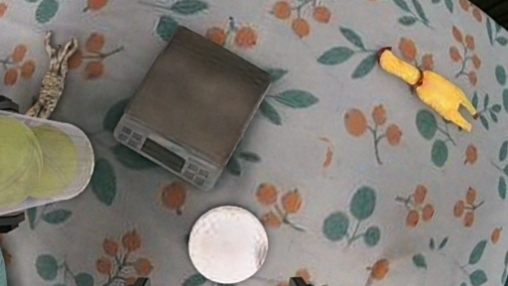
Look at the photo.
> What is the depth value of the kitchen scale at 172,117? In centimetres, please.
26.9 centimetres
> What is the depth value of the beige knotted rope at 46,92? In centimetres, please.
26.8 centimetres
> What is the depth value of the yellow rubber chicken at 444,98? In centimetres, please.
25.9 centimetres
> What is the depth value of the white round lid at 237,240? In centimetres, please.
29.1 centimetres
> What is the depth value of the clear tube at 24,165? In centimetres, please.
17.0 centimetres
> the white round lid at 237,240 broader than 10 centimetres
no
